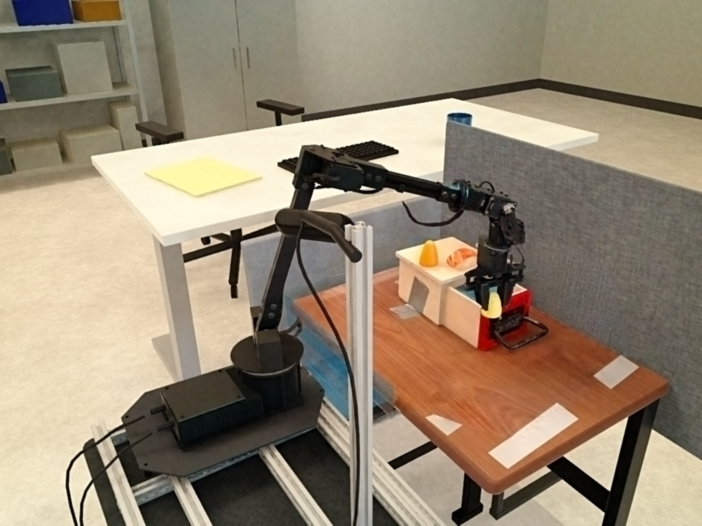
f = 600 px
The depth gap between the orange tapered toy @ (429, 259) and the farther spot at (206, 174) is 0.58 meters.
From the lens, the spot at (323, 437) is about 0.90 meters away.
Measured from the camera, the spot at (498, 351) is 1.05 meters away.
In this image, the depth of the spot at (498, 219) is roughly 0.89 meters.
